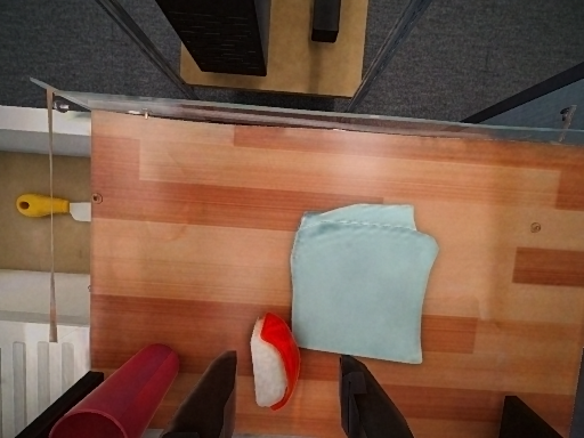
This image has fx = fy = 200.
1. What's the camera's distance to the pinkish red cup located at (151,381)? (in millimetres) Leave out the unit.
127
2. What's the camera's distance to the spot at (481,79)? (in millimetres) Leave out the unit.
655
3. What's the camera's distance to the knife located at (33,202)? (in millimetres) Leave out the unit.
235
4. What's the camera's distance to the mint green folded cloth located at (375,245)? (in millimetres) Leave out the unit.
147
